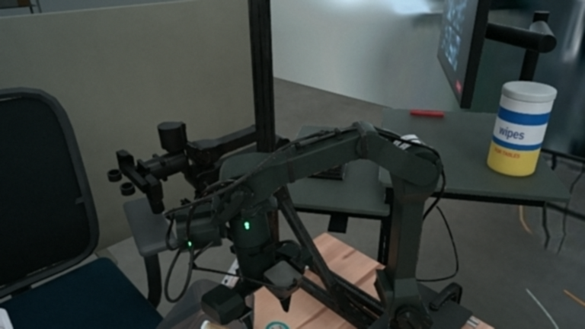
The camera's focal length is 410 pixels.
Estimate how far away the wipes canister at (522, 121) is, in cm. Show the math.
Physical size ≈ 24.1 cm
Opposite edges: (511, 175), (531, 82)
Size in pixels = √((531 − 511)² + (175 − 82)²) = 95 px
Distance from the camera = focal length × physical size / size in pixels = 410 × 24.1 / 95 = 104.0 cm
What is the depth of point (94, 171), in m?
2.215
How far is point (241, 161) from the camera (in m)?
0.578
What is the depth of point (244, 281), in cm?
62.4
